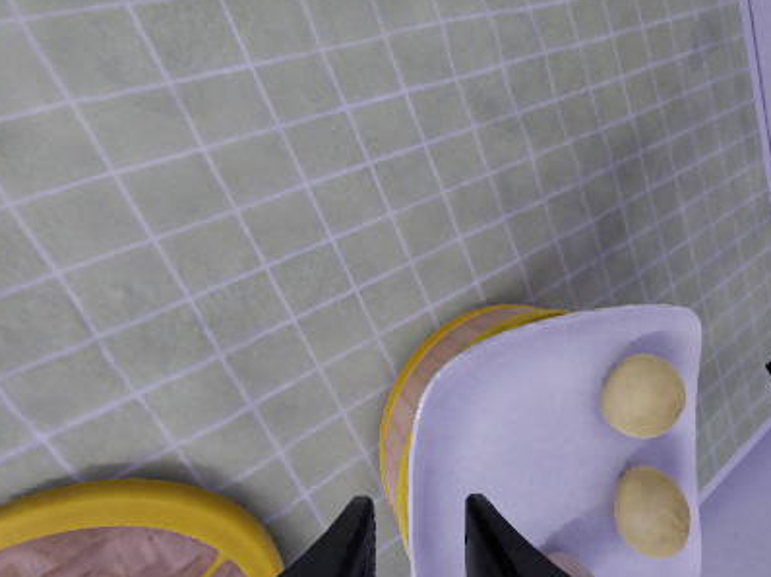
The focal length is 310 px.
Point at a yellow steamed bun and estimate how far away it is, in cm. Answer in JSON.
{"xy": [653, 403], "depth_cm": 18.3}
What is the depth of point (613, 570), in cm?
23.3
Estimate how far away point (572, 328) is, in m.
0.20
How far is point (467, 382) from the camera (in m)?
0.17
